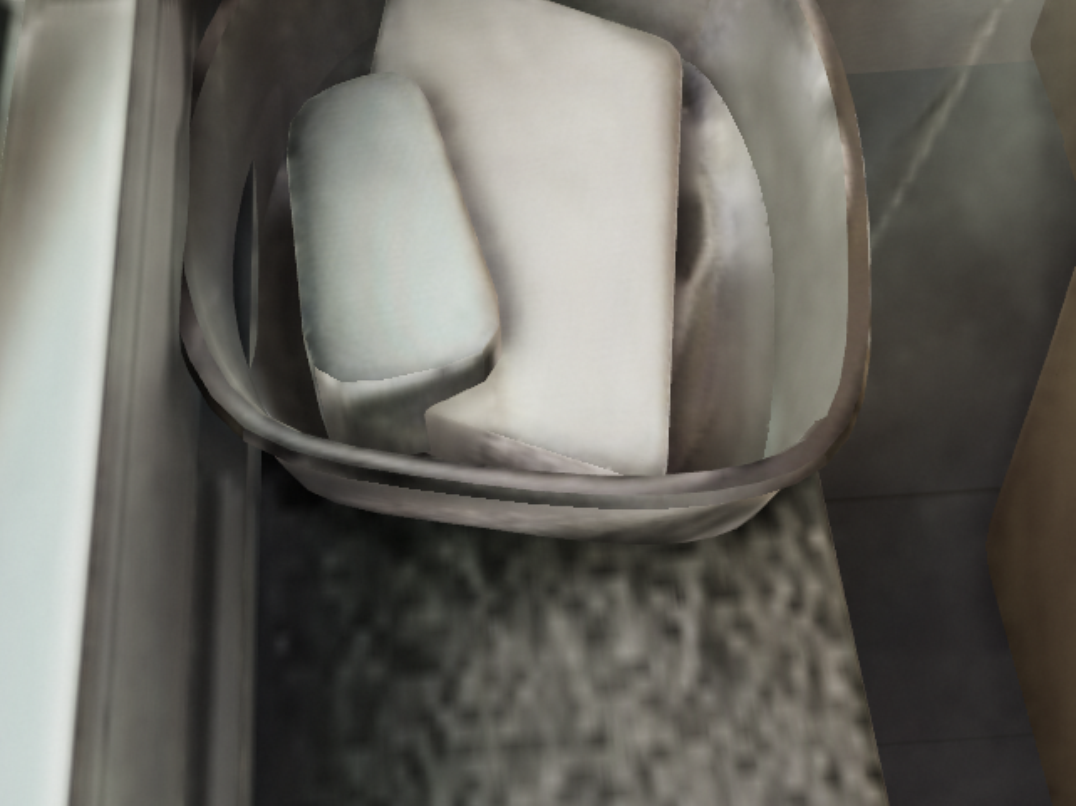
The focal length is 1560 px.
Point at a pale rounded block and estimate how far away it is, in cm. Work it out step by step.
Pixel: (372, 381)
Edges: (298, 286), (479, 244)
Apparent size = √((479 − 298)² + (286 − 244)²) = 186 px
Real size ≈ 2.3 cm
Distance = focal length × real size ÷ apparent size = 1560 × 2.3 ÷ 186 = 19.3 cm
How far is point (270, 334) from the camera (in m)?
0.21
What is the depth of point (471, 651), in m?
0.19
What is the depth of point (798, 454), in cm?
16.7
